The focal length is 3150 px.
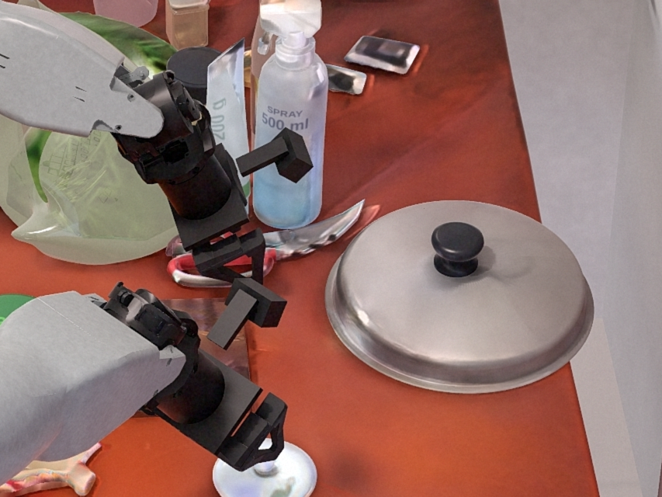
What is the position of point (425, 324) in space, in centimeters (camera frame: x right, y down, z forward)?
(8.6, 6.9, 285.7)

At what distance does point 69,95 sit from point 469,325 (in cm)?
42.1

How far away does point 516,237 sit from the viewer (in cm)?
294.5

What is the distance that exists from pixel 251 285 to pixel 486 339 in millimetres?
345

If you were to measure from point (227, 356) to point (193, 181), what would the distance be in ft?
0.536

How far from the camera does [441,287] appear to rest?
288.3 centimetres

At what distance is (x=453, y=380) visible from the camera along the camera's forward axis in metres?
2.840

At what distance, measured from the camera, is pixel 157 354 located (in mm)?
2399

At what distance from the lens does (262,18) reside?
287.9 cm

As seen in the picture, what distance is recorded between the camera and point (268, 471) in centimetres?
273.4

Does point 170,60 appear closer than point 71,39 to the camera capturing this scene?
No

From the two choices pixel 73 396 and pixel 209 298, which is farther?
pixel 209 298

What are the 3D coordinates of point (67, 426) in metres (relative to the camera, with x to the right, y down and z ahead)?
(-0.195, 0.131, 2.323)

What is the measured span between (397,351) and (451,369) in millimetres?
52

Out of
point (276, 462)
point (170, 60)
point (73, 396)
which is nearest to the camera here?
point (73, 396)

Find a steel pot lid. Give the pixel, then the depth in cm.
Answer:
(442,314), 286.2 cm

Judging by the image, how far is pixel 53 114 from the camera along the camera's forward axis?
276.0 cm

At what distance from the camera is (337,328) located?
114.12 inches
